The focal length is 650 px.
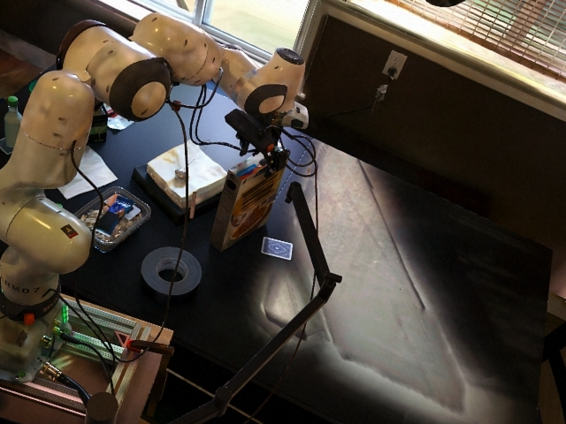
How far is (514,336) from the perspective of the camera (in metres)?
1.900

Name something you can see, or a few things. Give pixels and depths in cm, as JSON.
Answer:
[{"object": "black stand", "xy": [174, 209], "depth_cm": 182.5}, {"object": "clear plastic container", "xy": [105, 248], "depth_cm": 168.9}, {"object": "playing card", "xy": [279, 246], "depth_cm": 188.9}, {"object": "blue snack bar", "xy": [104, 223], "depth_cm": 167.8}]

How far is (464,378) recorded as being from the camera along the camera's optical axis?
5.740ft

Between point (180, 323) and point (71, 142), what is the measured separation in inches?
27.04

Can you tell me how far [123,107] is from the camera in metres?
1.055

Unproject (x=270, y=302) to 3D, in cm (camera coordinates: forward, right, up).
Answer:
(174.7, -3.4, -24.4)

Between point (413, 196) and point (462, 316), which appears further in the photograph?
point (413, 196)

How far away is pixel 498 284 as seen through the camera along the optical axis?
2026 mm

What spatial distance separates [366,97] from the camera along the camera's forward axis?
8.880ft

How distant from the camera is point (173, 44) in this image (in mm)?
1120

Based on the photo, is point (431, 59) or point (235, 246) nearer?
point (235, 246)

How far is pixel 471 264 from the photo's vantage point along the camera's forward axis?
80.94 inches

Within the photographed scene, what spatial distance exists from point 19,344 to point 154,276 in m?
0.407

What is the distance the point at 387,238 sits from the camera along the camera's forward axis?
203.3cm

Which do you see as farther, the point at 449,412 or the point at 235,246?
the point at 235,246

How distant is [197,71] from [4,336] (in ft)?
2.160

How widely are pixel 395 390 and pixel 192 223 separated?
2.371 ft

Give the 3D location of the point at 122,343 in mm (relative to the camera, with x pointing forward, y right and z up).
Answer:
(1460, -361, -295)
